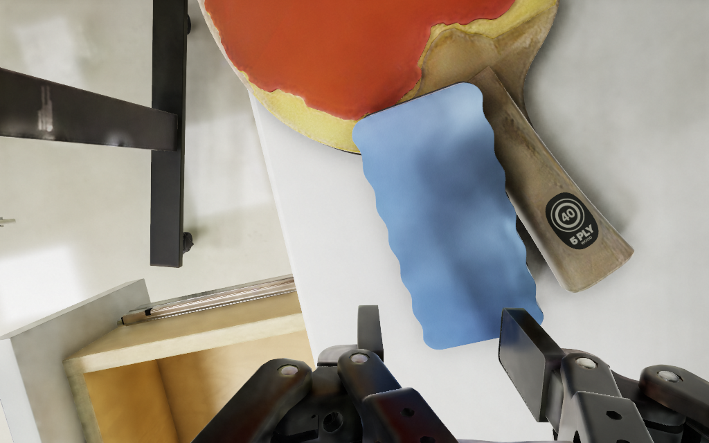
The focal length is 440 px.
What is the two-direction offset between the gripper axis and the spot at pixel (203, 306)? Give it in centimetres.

Left 15.5 centimeters; down 6.8 centimeters.

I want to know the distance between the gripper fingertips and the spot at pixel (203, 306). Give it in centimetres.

Approx. 25.2 centimeters.

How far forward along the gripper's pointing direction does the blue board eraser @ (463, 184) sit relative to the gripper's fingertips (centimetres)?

Approx. 1.6 centimeters.

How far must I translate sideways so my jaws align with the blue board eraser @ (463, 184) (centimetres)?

Right 1.1 centimeters.

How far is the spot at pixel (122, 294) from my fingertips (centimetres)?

Approx. 33.0 centimeters.

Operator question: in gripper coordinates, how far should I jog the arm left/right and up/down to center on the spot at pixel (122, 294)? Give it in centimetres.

Left 23.7 centimeters; down 7.0 centimeters.

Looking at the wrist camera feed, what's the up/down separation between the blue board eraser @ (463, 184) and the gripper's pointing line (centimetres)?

Up 5.3 centimeters.

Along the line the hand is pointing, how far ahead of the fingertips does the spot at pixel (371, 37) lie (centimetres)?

Approx. 4.7 centimeters.

